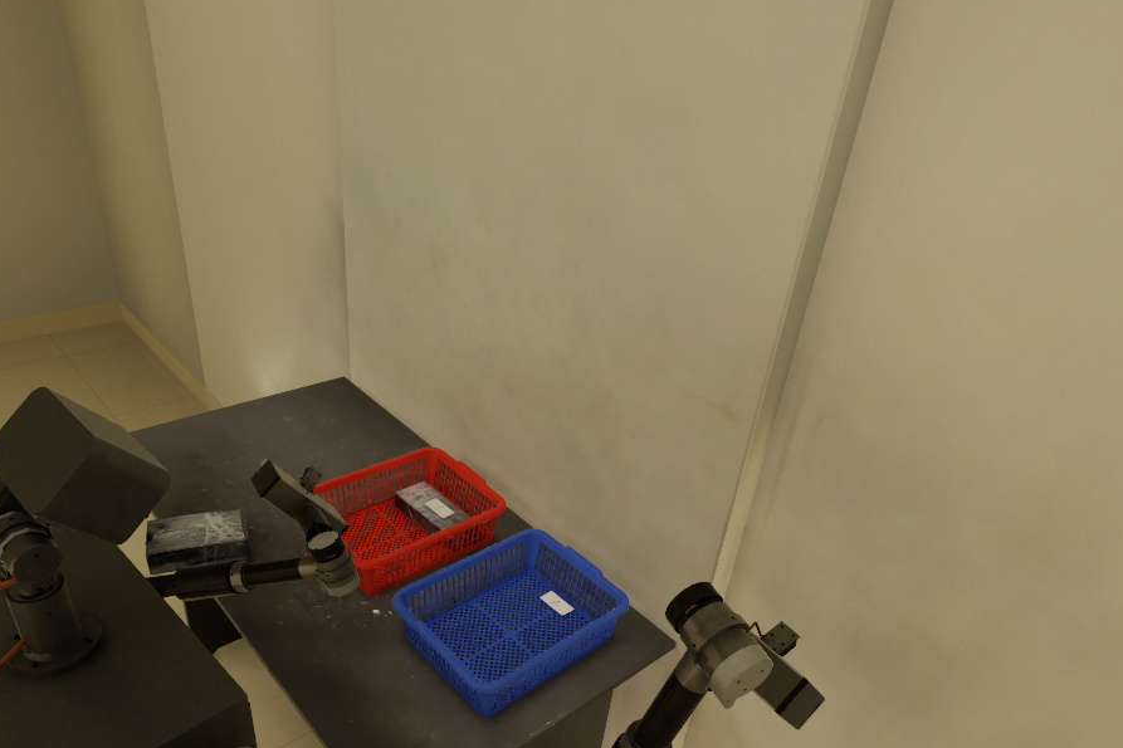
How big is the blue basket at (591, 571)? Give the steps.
True size ≈ 33.8 cm
Edges: (430, 662), (589, 560)
Size in pixels = √((589 - 430)² + (662 - 560)²) = 189 px
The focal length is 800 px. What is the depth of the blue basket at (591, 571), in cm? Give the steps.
Distance from the camera = focal length · true size / size in pixels = 800 · 33.8 / 189 = 143.1 cm
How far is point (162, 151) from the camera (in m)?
2.773
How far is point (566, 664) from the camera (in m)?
1.389
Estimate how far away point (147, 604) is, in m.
0.717
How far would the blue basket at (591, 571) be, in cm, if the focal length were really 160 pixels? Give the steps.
Distance from the camera = focal length · true size / size in pixels = 160 · 33.8 / 189 = 28.6 cm
